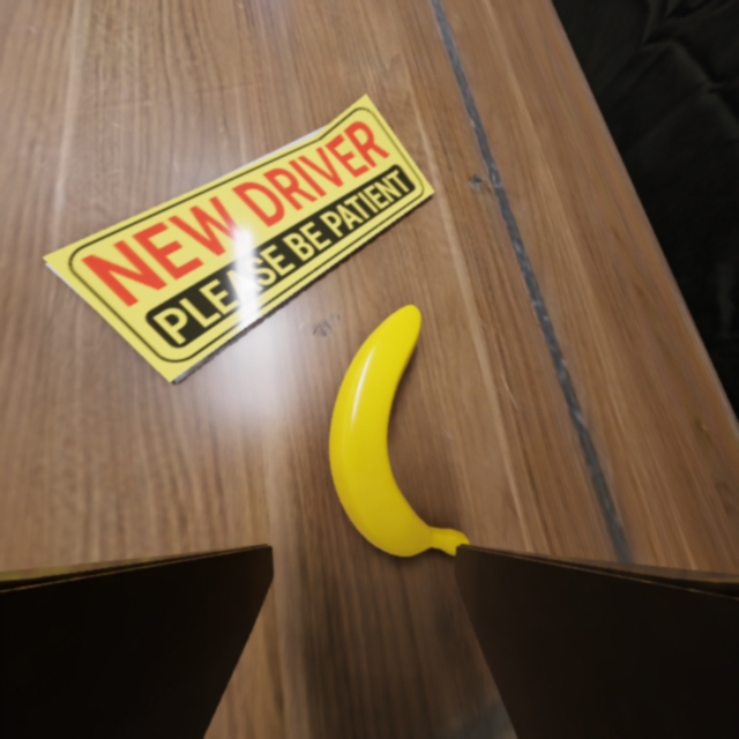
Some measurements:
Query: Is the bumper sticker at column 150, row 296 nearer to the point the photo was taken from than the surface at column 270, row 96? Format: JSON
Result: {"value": true}
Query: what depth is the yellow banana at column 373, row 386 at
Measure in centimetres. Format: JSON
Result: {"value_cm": 12.9}
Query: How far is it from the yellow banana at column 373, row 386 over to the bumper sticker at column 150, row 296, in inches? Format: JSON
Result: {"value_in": 5.8}
